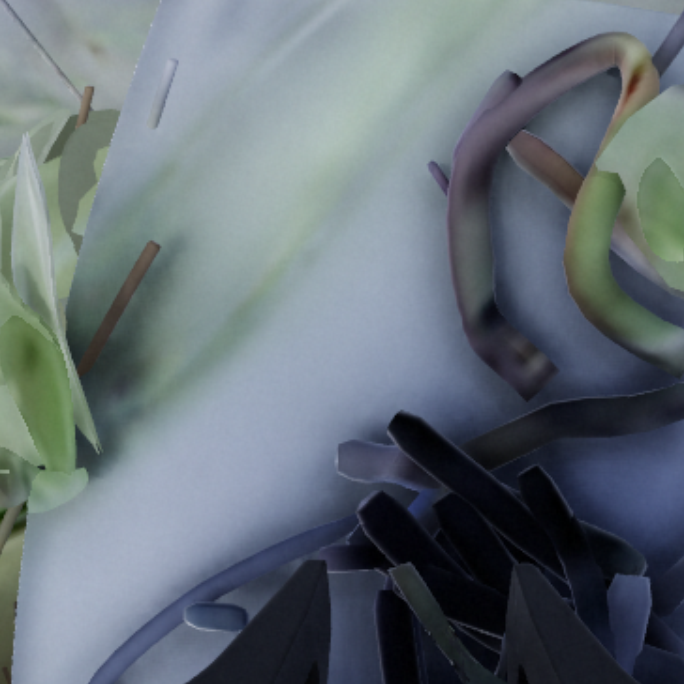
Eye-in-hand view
What's the range from the camera to the spot at pixel (560,357) (millimeters)? 144
Which sits closer to the camera, the spot at pixel (341,500) or the spot at pixel (399,211), in this frame? spot at pixel (341,500)
What depth does the camera see the spot at pixel (233,651) at (millimeters)? 74
Estimate depth: the spot at pixel (243,339). Measure in millimeters. 152
